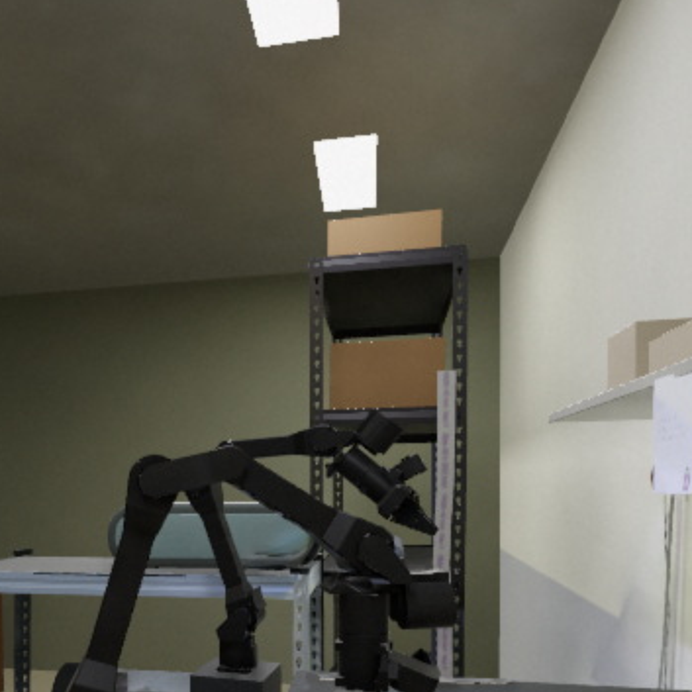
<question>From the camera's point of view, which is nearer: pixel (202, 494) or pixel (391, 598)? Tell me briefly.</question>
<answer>Should be pixel (391, 598).</answer>
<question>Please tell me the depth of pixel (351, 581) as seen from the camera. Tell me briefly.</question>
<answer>It's 0.8 metres away.</answer>
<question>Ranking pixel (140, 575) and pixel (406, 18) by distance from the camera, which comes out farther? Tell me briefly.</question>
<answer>It's pixel (406, 18).</answer>
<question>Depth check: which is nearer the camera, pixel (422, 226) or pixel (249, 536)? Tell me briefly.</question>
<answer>That would be pixel (249, 536).</answer>
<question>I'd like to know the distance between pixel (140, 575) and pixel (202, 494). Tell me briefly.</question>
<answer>Just about 0.6 metres.</answer>
